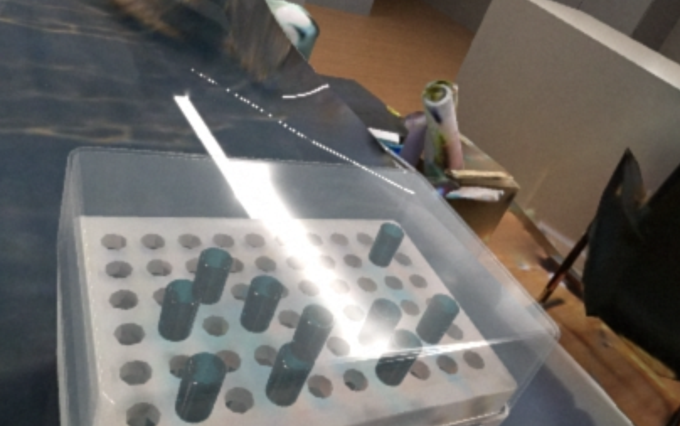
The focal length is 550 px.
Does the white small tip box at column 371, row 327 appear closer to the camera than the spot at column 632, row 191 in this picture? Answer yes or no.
Yes

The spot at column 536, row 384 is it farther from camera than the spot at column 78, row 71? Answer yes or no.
No

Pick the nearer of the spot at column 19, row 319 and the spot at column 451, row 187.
The spot at column 19, row 319

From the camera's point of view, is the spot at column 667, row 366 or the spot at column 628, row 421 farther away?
The spot at column 667, row 366

